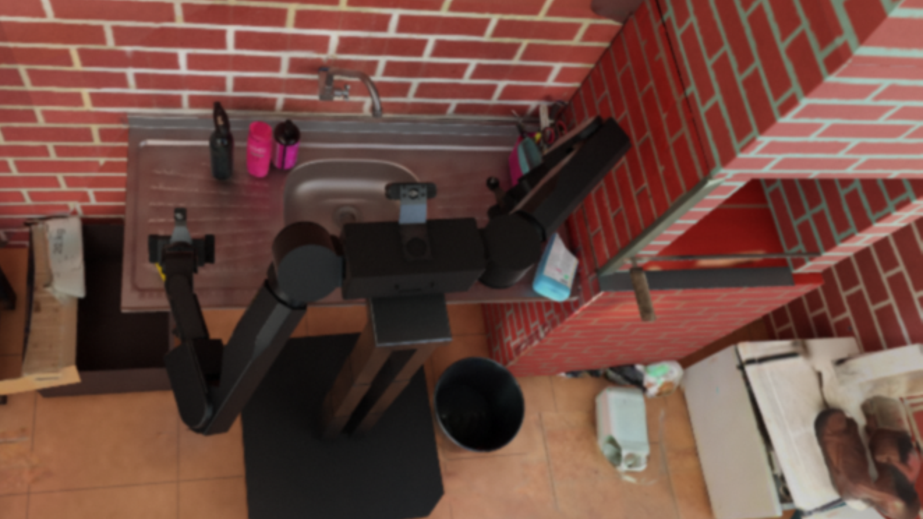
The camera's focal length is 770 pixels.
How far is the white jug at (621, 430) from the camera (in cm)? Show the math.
True size ≈ 30.4 cm
Opposite edges: (617, 385), (626, 472)
Size in pixels = √((626 - 617)² + (472 - 385)²) = 87 px
Distance from the camera = focal length · true size / size in pixels = 770 · 30.4 / 87 = 269.1 cm
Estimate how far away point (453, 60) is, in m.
1.971
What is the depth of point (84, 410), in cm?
254.1
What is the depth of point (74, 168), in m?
2.266
